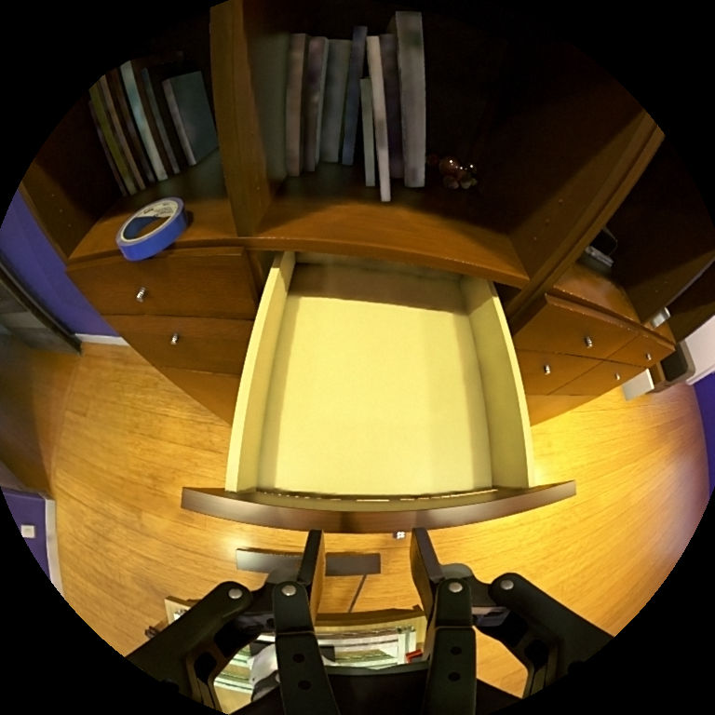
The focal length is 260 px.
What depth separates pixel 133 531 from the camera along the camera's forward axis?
792 millimetres

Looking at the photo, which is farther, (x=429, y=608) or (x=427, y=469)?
(x=427, y=469)

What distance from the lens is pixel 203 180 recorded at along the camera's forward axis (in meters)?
0.299

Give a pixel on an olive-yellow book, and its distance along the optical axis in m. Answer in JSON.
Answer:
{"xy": [128, 174], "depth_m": 0.245}

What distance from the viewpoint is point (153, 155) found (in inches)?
9.97

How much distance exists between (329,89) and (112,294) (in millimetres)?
450

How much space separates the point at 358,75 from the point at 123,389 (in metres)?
1.780

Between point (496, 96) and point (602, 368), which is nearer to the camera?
point (496, 96)

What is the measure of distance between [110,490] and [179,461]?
1.828ft

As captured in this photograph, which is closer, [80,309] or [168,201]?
[168,201]

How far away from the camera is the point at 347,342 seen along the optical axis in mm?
339

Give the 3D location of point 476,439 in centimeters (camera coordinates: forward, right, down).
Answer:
(29.9, 15.1, 10.5)

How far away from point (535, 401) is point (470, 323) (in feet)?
1.680

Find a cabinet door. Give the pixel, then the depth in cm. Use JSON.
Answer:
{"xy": [223, 404], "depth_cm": 76.2}

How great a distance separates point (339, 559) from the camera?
0.866m

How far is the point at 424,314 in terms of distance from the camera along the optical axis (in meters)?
0.377

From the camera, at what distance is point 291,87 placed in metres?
0.188

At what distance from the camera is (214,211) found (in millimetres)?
258

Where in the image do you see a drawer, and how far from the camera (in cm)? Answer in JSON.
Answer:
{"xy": [586, 330], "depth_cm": 32.8}

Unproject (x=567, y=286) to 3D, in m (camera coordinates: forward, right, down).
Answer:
(0.288, 0.308, -0.105)

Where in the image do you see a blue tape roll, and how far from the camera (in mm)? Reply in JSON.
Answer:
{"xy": [179, 215], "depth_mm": 220}
